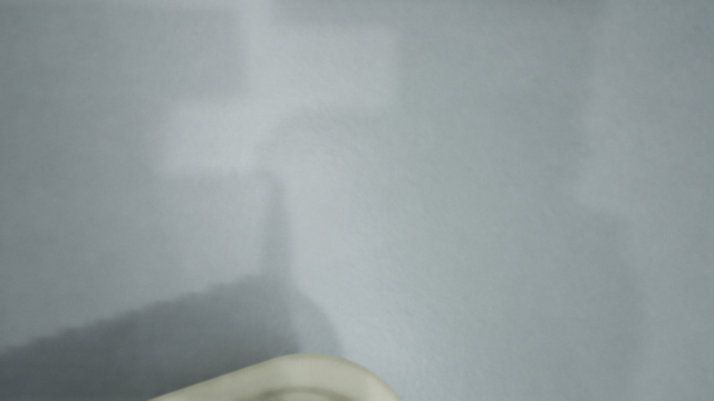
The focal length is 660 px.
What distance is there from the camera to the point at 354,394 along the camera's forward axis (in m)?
0.136

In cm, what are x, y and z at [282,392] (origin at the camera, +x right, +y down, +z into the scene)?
(-1.6, 4.0, 13.8)

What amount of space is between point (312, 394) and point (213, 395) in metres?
0.022

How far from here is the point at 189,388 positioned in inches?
5.13

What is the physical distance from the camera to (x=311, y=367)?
13.5 cm

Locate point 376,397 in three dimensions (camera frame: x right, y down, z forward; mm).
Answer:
(4, 41, 137)

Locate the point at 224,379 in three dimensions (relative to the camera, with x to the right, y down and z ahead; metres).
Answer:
(-0.027, 0.036, 0.132)

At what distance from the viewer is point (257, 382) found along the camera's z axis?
13.2 cm

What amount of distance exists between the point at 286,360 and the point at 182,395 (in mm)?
21

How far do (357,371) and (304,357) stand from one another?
0.012 meters

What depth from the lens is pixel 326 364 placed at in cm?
13.6

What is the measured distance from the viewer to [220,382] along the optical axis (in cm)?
13.1

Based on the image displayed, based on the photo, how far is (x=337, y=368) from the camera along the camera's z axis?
13.6cm

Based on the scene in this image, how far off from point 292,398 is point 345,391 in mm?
12

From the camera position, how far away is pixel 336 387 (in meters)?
0.136

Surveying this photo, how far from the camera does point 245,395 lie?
0.430 feet
